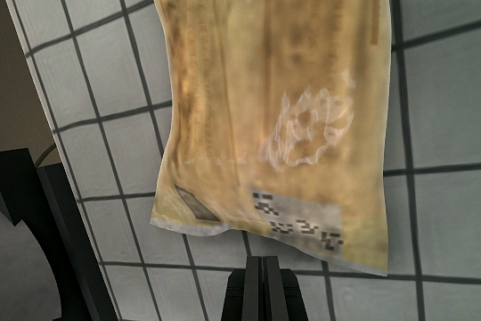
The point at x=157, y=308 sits 0.102m from the gripper's fingertips.
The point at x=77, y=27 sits 0.163m from the gripper's fingertips.
